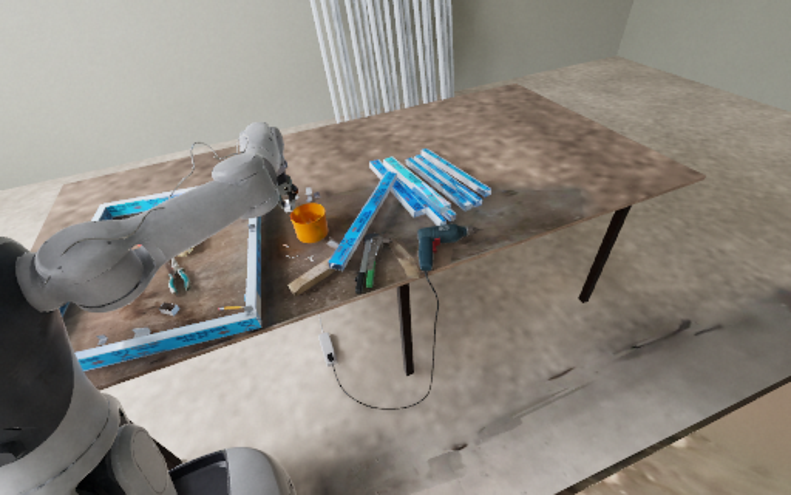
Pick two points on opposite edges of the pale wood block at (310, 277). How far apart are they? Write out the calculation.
Actual size ~ 13.6 cm
Endpoints: (290, 292), (328, 266)
Size in the image = sqrt((328 - 290)**2 + (292 - 266)**2) = 46 px
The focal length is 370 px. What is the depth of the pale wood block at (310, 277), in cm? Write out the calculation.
Distance = focal length * actual size / size in the image = 370 * 13.6 / 46 = 109.4 cm
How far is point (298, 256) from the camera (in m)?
1.225
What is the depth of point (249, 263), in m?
1.140
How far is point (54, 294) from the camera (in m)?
0.565
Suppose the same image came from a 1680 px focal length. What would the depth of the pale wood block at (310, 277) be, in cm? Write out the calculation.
Distance = focal length * actual size / size in the image = 1680 * 13.6 / 46 = 496.7 cm
